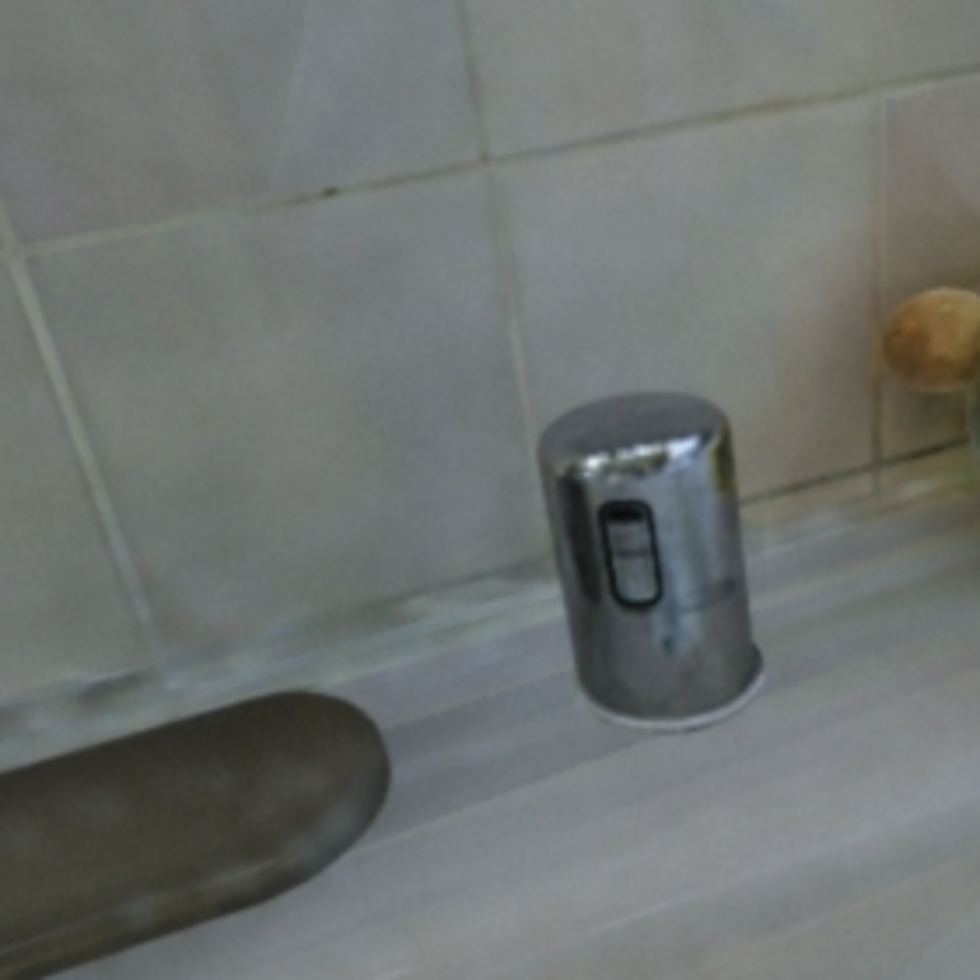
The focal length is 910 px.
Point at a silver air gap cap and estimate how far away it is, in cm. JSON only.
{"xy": [673, 551], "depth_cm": 18.6}
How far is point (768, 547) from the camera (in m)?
0.269
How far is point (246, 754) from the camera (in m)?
0.201
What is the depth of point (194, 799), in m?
0.191
